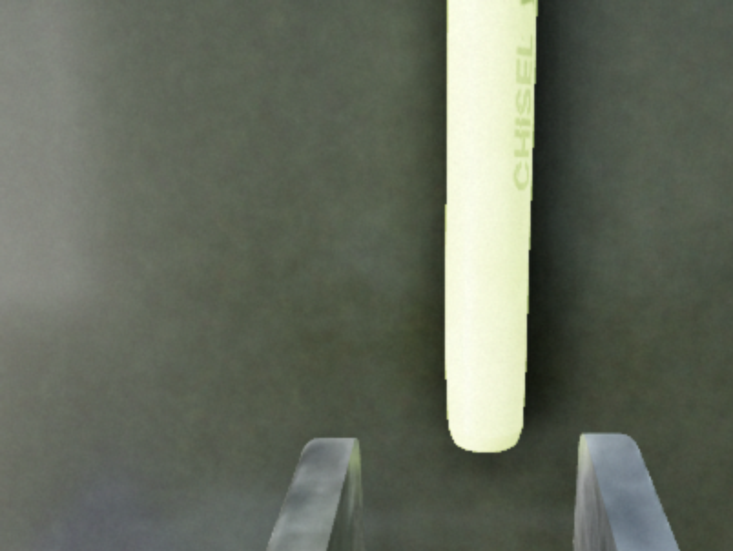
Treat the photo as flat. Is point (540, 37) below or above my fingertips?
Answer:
above
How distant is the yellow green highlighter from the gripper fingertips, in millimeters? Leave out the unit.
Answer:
35
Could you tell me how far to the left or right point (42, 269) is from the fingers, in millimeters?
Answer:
76 left
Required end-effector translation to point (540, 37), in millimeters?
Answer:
12 right, 56 up and 51 forward
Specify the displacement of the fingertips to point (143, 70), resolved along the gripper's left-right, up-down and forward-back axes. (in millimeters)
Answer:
55 left, 51 up and 51 forward
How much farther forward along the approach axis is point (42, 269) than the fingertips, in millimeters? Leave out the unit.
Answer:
44
